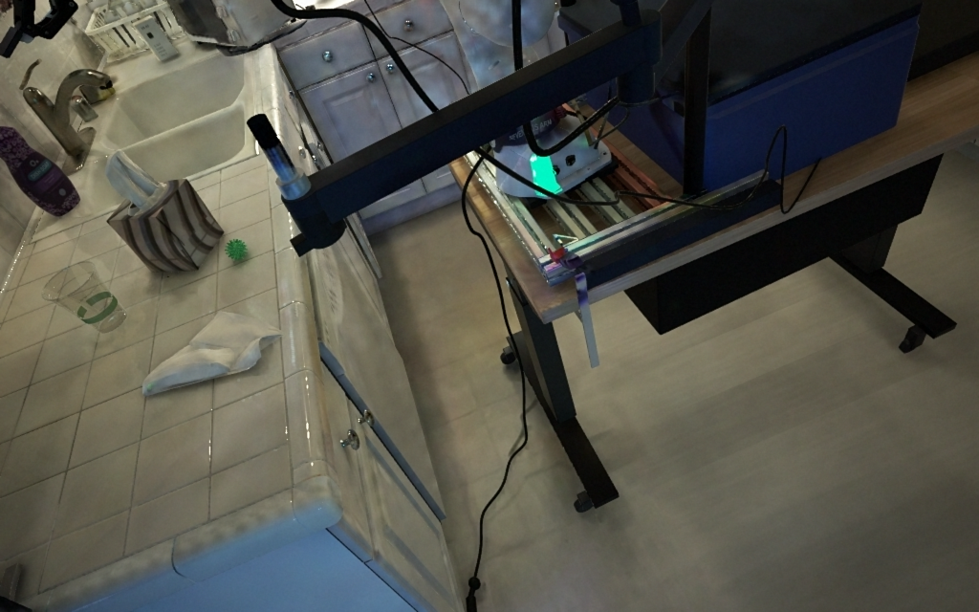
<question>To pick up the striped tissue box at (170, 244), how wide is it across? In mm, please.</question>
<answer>161 millimetres</answer>
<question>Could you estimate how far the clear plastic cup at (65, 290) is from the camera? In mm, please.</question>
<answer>1025 millimetres</answer>
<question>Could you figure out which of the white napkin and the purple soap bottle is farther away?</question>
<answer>the purple soap bottle</answer>
